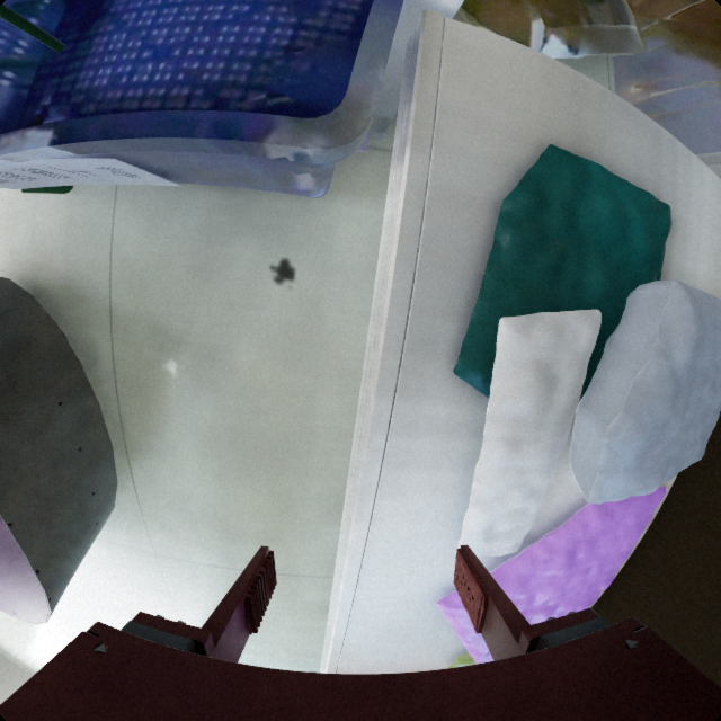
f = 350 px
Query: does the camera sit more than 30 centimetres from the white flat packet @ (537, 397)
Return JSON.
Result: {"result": false}
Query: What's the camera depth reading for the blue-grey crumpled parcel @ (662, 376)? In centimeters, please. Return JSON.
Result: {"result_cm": 13.6}
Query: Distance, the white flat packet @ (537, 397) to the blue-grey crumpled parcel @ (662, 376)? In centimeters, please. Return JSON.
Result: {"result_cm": 7.4}
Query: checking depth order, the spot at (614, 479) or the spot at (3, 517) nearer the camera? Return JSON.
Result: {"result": "spot at (614, 479)"}
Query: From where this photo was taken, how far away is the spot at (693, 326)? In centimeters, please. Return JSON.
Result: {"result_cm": 12.7}
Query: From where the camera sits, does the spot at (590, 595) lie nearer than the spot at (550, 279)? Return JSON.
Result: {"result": false}
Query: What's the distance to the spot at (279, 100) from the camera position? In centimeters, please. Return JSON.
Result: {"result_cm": 35.2}
